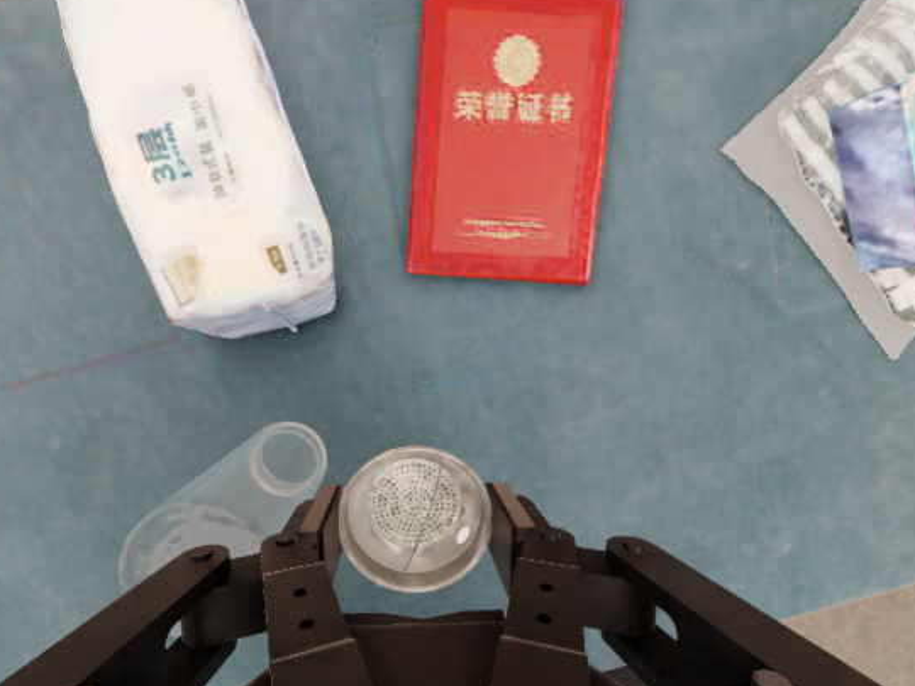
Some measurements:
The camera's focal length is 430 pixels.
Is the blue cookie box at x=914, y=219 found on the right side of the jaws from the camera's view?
Yep.
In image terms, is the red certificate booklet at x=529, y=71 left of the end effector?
Nope.
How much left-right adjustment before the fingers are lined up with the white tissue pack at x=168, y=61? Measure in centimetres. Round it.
About 14cm to the left, I think.
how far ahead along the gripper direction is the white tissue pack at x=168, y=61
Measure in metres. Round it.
About 0.14m.
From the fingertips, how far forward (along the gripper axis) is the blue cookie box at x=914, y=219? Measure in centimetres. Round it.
18cm or so.
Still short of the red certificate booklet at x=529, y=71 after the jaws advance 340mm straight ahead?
Nope.
